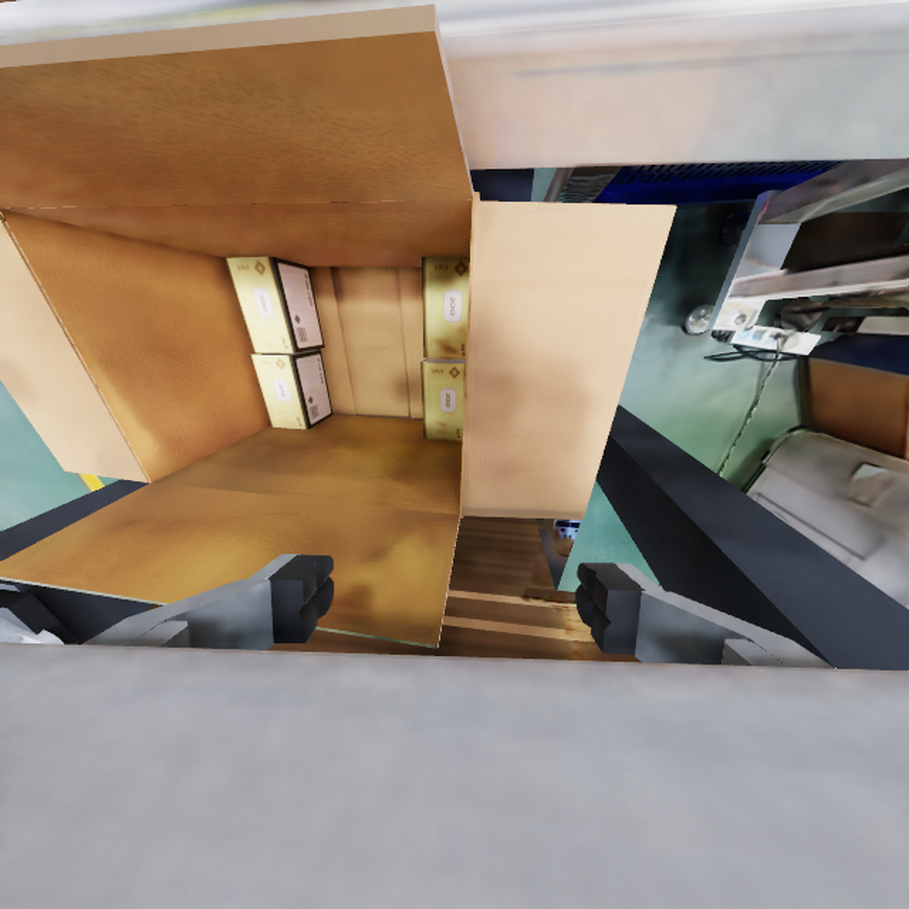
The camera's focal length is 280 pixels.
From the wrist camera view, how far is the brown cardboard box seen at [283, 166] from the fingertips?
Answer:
approx. 0.195 m
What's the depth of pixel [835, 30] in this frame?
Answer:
approx. 0.081 m
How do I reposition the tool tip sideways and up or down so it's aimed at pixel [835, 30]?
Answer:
0.112 m to the right; 0.165 m up
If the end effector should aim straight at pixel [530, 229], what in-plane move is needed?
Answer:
0.045 m to the right; 0.168 m up
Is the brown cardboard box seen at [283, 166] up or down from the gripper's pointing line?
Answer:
up
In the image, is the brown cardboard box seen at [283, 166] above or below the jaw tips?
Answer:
above
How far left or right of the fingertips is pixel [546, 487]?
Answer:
0.082 m to the right
